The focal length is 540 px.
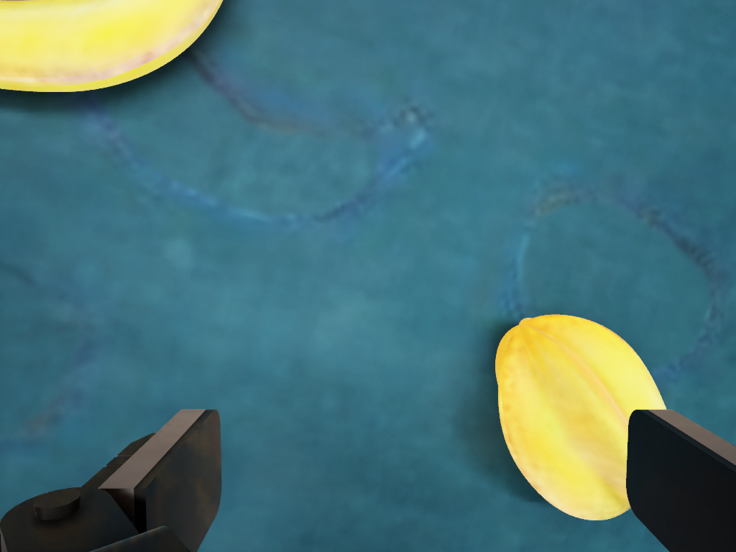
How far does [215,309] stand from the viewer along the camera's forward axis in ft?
0.801

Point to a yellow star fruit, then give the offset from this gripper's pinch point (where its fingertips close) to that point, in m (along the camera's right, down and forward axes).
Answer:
(581, 442), offset (0.074, 0.030, 0.097)

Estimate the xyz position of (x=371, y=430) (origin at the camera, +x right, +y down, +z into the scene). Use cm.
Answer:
(0.2, 7.4, 25.7)

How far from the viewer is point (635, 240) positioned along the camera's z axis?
269mm

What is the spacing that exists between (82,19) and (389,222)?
0.146 metres

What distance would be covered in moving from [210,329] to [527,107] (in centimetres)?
18.3

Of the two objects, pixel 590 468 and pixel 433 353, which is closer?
pixel 590 468

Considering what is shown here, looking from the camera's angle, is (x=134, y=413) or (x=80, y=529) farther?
(x=134, y=413)

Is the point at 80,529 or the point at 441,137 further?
the point at 441,137

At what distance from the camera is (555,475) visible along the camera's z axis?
224 millimetres

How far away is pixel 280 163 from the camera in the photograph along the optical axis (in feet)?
0.802

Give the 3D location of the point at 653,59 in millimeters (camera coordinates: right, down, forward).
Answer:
(141, -107, 265)

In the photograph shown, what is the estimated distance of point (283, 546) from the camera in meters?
0.255

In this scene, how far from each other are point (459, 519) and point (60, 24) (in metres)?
0.274

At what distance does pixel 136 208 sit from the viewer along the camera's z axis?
237 mm

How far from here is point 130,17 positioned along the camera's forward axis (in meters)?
0.201

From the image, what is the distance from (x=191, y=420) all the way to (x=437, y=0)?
0.225 m

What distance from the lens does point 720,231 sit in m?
0.275
